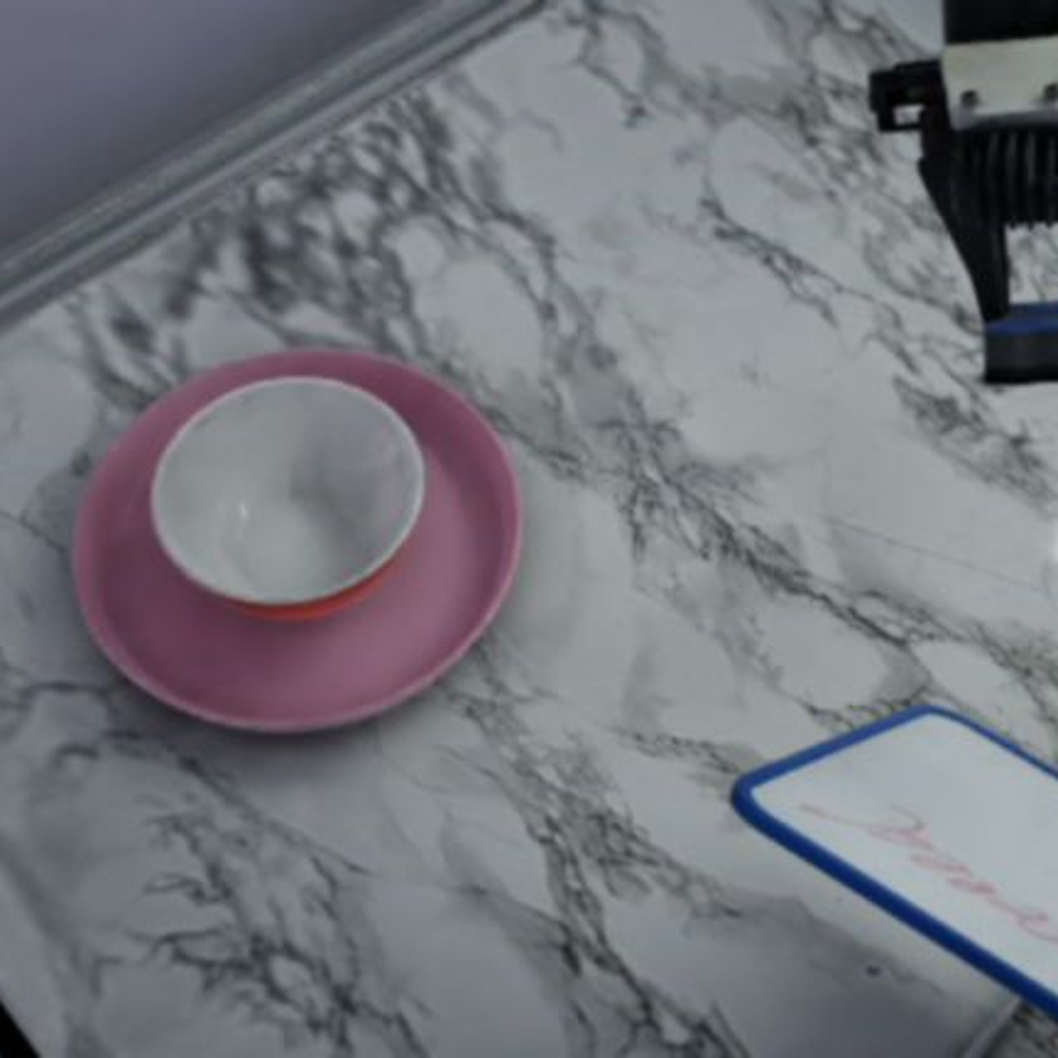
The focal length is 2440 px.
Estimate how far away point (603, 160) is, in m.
1.23
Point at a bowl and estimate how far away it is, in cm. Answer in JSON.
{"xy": [285, 520], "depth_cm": 109.8}
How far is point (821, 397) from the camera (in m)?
1.14
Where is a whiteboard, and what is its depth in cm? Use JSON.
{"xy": [1029, 848], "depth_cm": 84.3}
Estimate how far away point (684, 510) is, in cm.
111.2
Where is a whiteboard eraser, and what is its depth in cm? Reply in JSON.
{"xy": [1046, 351], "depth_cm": 79.2}
